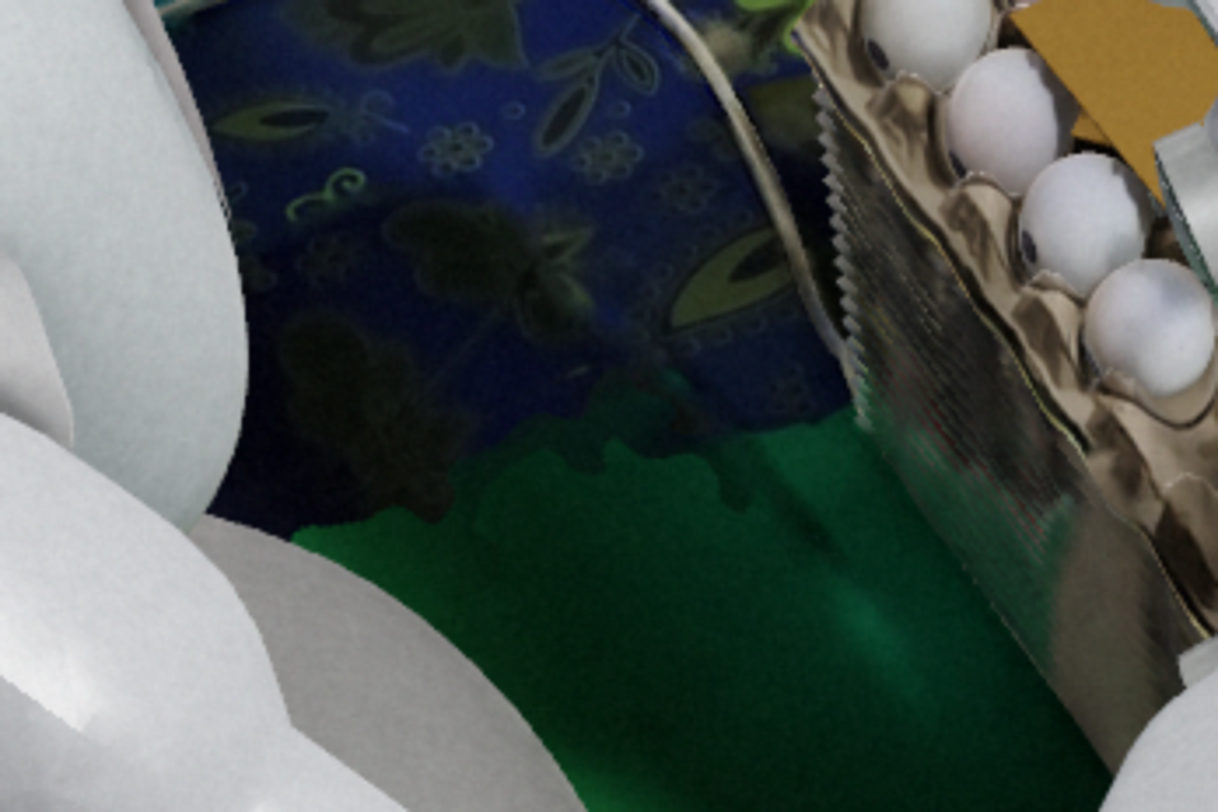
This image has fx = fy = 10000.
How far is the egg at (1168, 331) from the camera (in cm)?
318.2
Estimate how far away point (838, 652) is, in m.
3.372
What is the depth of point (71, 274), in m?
2.517
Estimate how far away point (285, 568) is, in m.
3.087
